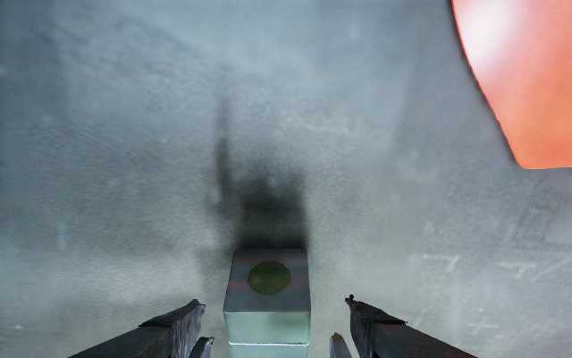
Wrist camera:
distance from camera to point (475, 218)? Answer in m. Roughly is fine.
0.15 meters.
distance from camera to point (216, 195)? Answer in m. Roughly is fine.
0.14 meters.
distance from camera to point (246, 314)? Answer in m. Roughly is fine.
0.13 meters.
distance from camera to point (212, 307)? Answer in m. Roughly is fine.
0.18 meters.
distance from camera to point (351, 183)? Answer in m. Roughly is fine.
0.14 meters.
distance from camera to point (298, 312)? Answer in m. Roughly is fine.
0.13 meters.
